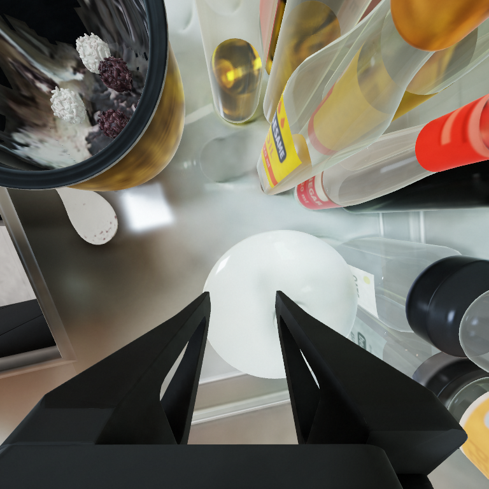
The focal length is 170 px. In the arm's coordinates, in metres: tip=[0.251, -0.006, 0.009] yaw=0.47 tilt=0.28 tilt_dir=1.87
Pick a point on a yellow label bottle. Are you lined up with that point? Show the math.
Yellow label bottle: pixel (311, 109)
Spot straight below the gripper: (240, 269)
Offset right in the image: about 0.039 m
Offset up in the image: about 0.109 m
Image right, in the arm's axes = (cos(yaw), sin(yaw)) = (cos(0.47), sin(0.47)) = (0.892, 0.453)
Image up, in the arm's axes = (-sin(yaw), cos(yaw)) = (-0.453, 0.892)
Move = offset right * image right + offset up * image up = 0.039 * (0.892, 0.453) + 0.109 * (-0.453, 0.892) = (-0.015, 0.115) m
Target = tip + move = (0.251, -0.006) + (-0.015, 0.115) = (0.236, 0.109) m
Length of the move = sqrt((-0.015)^2 + 0.115^2) = 0.116 m
Lined up (within 0.02 m)? 0.116 >= 0.02, so no
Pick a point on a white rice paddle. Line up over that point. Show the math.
White rice paddle: pixel (97, 210)
Spot straight below the gripper: (240, 269)
Offset right in the image: about -0.217 m
Offset up in the image: about 0.065 m
Image right, in the arm's axes = (cos(yaw), sin(yaw)) = (cos(0.47), sin(0.47)) = (0.892, 0.453)
Image up, in the arm's axes = (-sin(yaw), cos(yaw)) = (-0.453, 0.892)
Move = offset right * image right + offset up * image up = -0.217 * (0.892, 0.453) + 0.065 * (-0.453, 0.892) = (-0.223, -0.040) m
Target = tip + move = (0.251, -0.006) + (-0.223, -0.040) = (0.028, -0.046) m
Length of the move = sqrt((-0.223)^2 + (-0.040)^2) = 0.227 m
Lined up before moving (within 0.02 m)? 0.227 >= 0.02, so no
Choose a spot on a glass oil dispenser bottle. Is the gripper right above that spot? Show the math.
Glass oil dispenser bottle: pixel (234, 70)
Spot straight below the gripper: (240, 269)
Offset right in the image: about -0.003 m
Offset up in the image: about 0.192 m
Image right, in the arm's axes = (cos(yaw), sin(yaw)) = (cos(0.47), sin(0.47)) = (0.892, 0.453)
Image up, in the arm's axes = (-sin(yaw), cos(yaw)) = (-0.453, 0.892)
Move = offset right * image right + offset up * image up = -0.003 * (0.892, 0.453) + 0.192 * (-0.453, 0.892) = (-0.090, 0.170) m
Target = tip + move = (0.251, -0.006) + (-0.090, 0.170) = (0.161, 0.164) m
Length of the move = sqrt((-0.090)^2 + 0.170^2) = 0.192 m
Lined up (within 0.02 m)? 0.192 >= 0.02, so no
